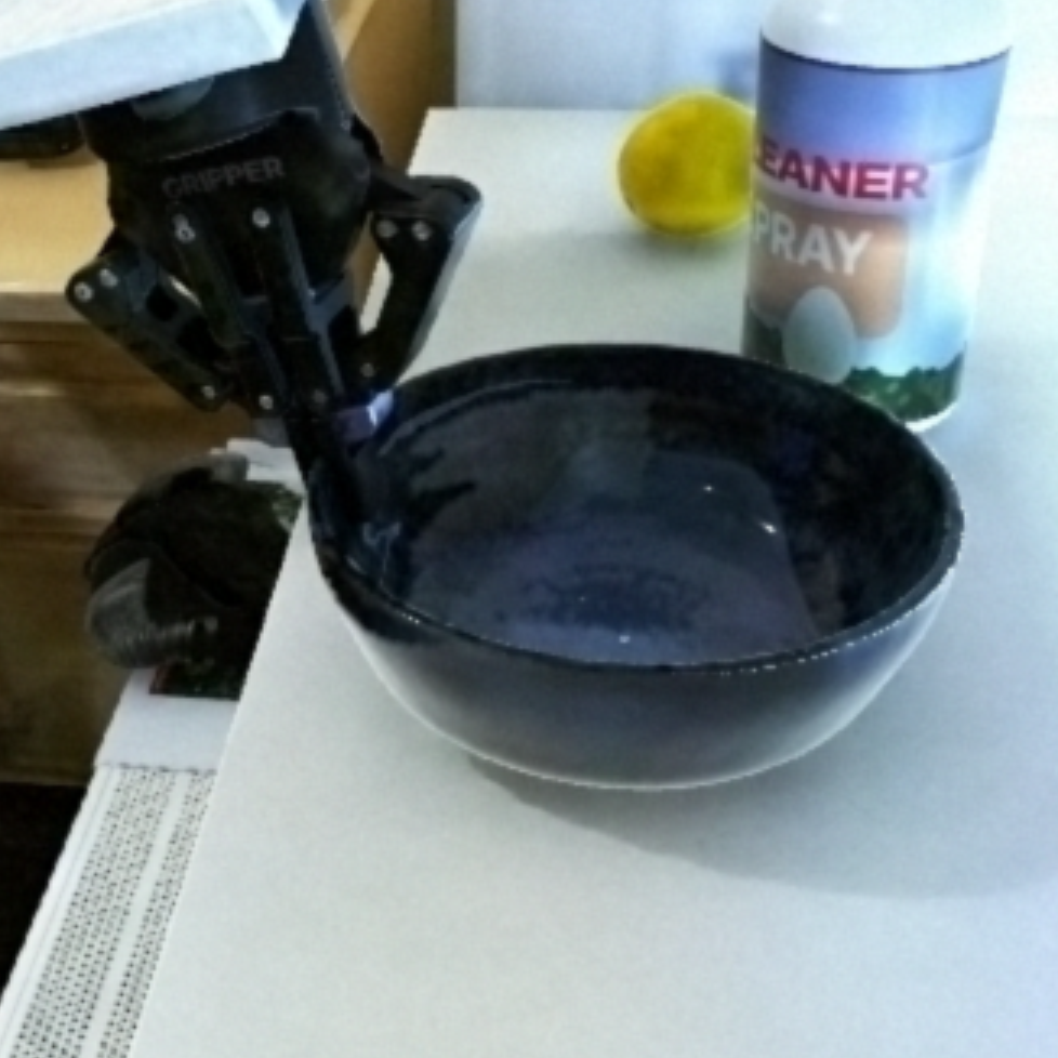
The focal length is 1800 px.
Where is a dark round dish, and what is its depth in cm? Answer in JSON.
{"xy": [572, 608], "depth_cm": 56.7}
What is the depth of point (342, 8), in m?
1.374
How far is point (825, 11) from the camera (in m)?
0.604
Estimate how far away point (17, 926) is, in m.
1.567
